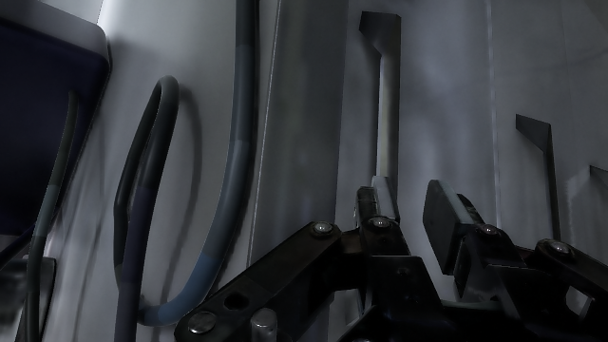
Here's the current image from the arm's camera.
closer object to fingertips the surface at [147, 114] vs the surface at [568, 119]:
surface at [147, 114]
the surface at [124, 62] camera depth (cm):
40.1
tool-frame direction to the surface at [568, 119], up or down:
down
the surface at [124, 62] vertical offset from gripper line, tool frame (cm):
up 1.8
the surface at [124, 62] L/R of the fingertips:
left
